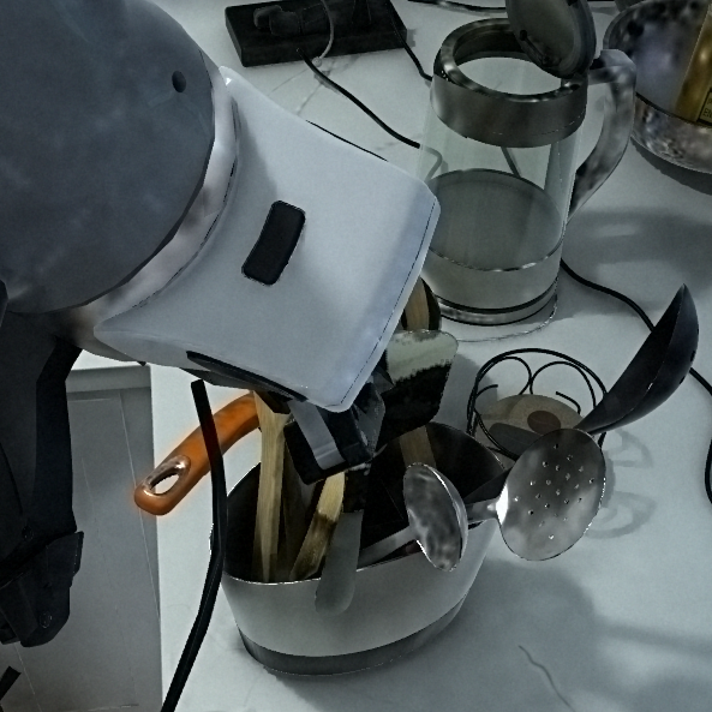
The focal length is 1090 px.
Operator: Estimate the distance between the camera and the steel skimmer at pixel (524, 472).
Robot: 0.683 m
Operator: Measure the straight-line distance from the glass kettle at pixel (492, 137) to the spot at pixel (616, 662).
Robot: 0.433 m
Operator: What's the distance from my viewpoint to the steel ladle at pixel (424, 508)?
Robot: 0.671 m
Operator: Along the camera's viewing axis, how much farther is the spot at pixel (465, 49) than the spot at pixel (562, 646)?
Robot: 0.162 m
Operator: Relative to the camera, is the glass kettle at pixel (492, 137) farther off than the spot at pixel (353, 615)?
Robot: yes
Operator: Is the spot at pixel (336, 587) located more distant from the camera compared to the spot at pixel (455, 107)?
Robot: no
